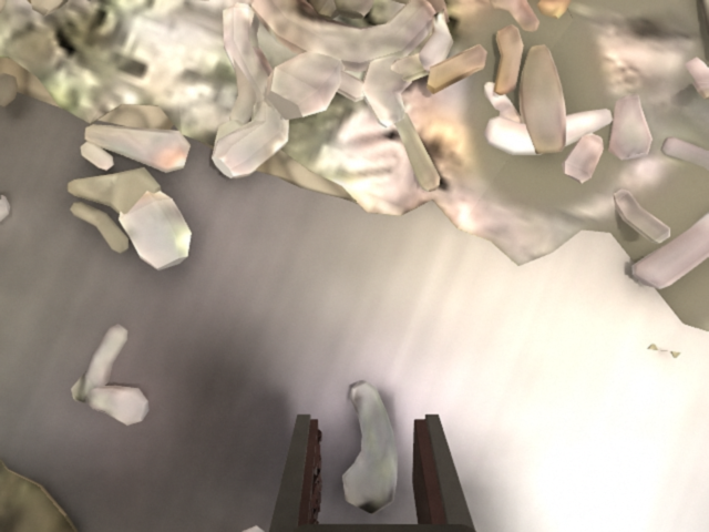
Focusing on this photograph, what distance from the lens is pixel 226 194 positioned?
223 mm

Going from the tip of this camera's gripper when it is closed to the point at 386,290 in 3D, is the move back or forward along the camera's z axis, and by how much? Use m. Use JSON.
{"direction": "forward", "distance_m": 0.035}

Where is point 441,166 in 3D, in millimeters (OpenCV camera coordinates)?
(27, -31, 223)

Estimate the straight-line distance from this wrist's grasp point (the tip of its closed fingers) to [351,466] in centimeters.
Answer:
3.2

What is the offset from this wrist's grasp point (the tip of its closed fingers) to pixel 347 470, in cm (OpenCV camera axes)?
(-0.6, 1.4, 2.9)

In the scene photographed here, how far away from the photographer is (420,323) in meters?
0.22

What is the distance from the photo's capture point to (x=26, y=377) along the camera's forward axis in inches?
8.59

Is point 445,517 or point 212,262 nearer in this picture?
point 445,517

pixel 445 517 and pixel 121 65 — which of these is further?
pixel 121 65

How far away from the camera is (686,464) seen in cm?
21.7

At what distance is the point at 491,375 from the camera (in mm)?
219

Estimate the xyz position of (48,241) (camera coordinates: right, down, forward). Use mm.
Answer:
(-97, -8, 222)

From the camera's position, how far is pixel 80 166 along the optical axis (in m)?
0.22

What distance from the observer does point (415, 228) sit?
0.22m

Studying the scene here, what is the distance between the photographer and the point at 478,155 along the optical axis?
0.731 feet

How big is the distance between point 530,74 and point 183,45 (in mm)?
110

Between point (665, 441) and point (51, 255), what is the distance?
200 millimetres

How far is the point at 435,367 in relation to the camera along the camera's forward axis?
0.22m

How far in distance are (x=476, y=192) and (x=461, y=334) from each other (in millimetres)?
45

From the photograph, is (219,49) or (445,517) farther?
(219,49)

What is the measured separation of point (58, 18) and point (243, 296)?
0.11 meters

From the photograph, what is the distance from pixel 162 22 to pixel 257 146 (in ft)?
0.18

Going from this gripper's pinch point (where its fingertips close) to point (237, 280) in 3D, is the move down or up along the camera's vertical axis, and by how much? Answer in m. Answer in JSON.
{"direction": "up", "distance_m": 0.044}

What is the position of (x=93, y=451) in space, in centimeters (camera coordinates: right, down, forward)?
(-8.0, 5.7, 21.6)

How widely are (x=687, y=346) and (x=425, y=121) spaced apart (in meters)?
0.11
